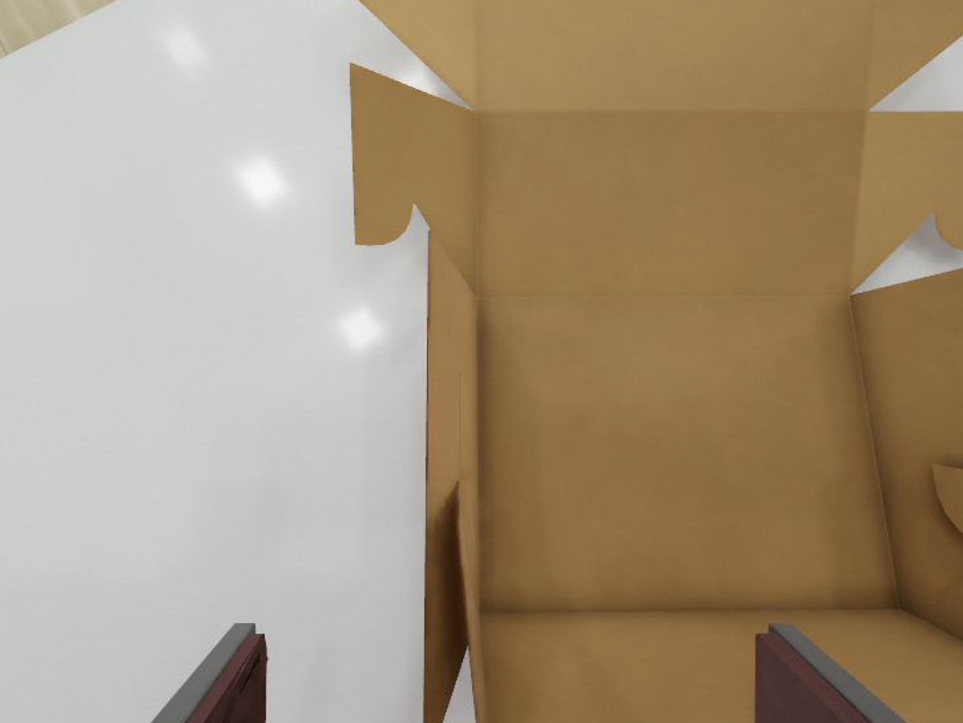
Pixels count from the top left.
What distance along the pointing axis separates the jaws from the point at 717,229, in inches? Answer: 4.4 in
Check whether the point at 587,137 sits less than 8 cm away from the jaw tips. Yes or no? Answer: no
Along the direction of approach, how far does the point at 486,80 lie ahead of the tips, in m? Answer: 0.106 m
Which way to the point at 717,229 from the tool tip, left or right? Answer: right
